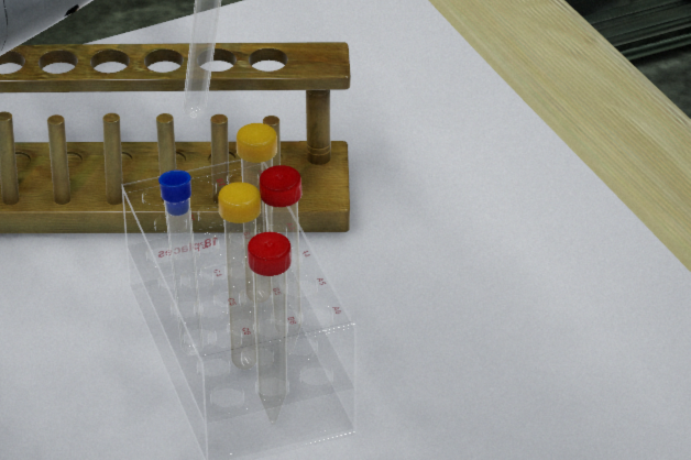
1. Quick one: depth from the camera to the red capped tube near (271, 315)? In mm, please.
1060
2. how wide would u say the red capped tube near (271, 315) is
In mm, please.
16
